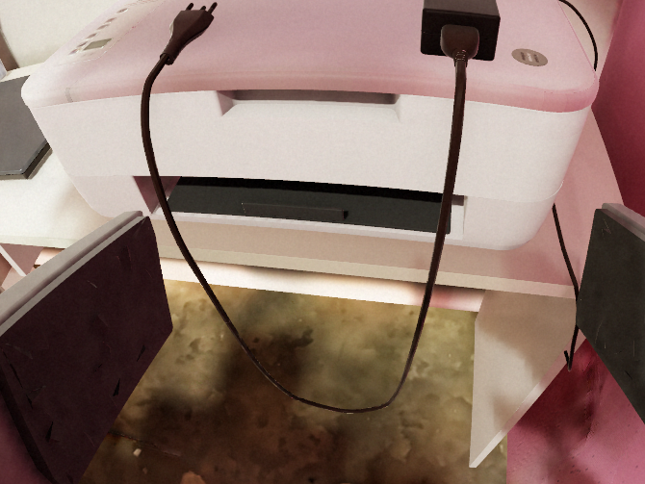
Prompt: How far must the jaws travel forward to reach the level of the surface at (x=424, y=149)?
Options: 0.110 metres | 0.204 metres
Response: 0.204 metres

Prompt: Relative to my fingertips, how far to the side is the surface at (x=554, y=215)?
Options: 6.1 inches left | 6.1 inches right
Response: 6.1 inches right

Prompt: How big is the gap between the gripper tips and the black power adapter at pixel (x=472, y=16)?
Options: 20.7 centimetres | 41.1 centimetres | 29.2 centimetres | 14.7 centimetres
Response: 20.7 centimetres

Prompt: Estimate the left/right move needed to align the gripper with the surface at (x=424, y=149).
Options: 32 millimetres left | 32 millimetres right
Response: 32 millimetres right

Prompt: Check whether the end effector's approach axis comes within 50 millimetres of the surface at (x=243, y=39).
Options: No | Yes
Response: No

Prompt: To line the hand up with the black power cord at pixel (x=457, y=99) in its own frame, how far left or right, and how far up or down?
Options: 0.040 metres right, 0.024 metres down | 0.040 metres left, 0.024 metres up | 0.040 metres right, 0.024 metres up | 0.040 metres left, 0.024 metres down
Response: 0.040 metres right, 0.024 metres up

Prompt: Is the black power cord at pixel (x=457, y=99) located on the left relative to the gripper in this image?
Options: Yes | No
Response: No

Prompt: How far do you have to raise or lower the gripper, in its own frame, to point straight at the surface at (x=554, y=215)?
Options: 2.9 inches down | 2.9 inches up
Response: 2.9 inches down

